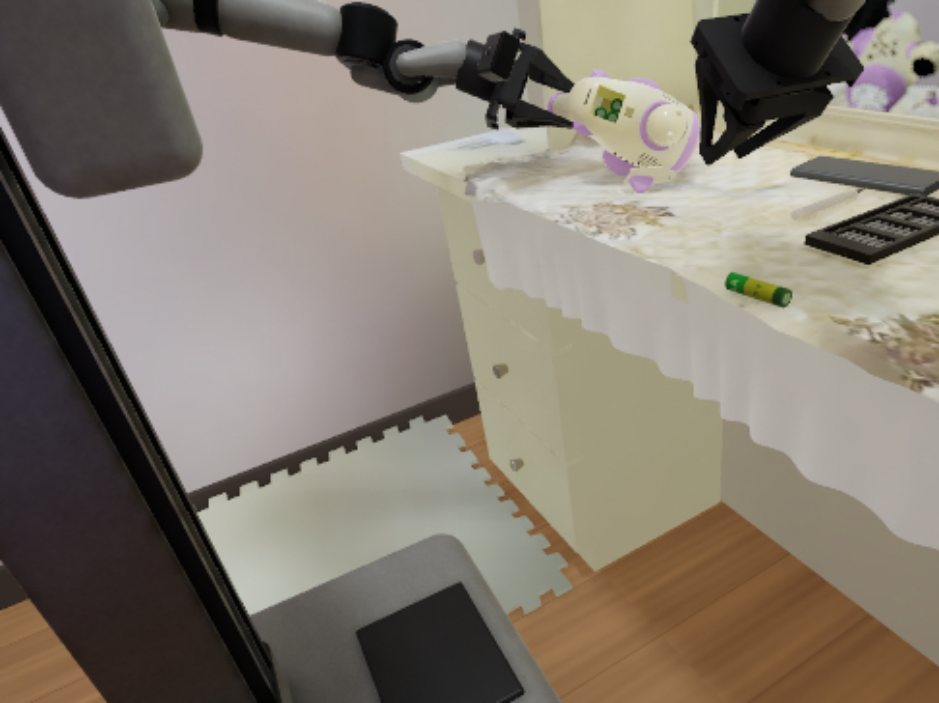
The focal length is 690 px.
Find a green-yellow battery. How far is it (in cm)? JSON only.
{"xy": [752, 286], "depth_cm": 49.8}
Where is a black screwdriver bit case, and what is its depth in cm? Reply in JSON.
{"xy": [827, 240], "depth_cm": 56.2}
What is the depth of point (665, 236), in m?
0.630
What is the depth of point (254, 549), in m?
1.290
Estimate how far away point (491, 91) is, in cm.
78.3
